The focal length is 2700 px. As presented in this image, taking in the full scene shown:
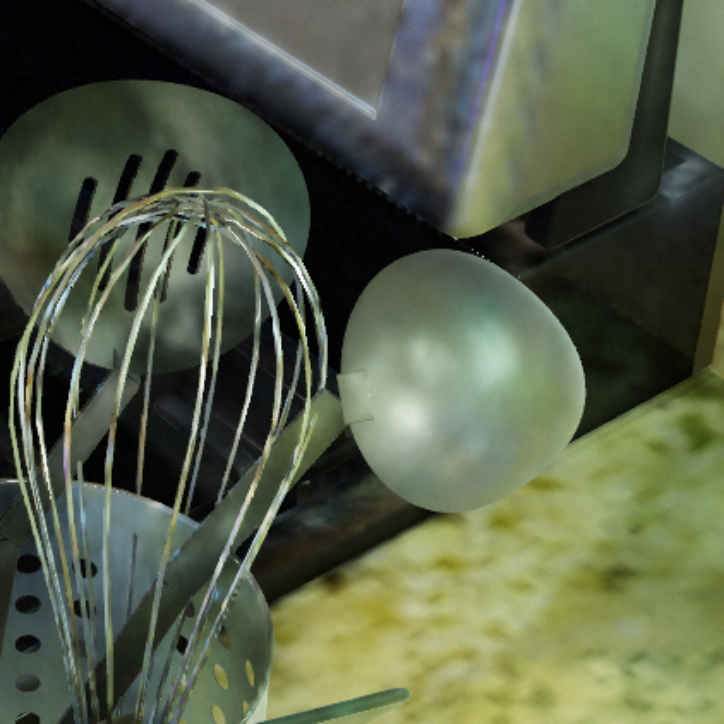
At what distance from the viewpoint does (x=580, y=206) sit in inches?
38.31

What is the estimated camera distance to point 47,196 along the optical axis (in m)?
0.735

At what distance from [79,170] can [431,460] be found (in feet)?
0.432

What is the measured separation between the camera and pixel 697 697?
942 mm

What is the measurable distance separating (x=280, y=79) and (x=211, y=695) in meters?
0.305

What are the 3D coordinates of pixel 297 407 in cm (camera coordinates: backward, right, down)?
(-104.9, -2.5, 1.8)

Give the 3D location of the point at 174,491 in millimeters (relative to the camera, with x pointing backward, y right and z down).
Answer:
(-1041, -73, 50)

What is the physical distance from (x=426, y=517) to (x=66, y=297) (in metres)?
0.326

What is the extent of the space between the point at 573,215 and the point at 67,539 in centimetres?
29.8

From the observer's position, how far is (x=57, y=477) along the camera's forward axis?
72.6cm

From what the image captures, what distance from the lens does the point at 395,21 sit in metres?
0.935

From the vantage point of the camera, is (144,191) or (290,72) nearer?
(144,191)

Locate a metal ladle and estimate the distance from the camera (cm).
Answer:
(443,326), 70.3 cm

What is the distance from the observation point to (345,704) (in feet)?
1.810

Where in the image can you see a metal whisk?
(67, 640)

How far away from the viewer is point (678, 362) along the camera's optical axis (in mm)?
1079

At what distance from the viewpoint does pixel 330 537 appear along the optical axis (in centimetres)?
98.2
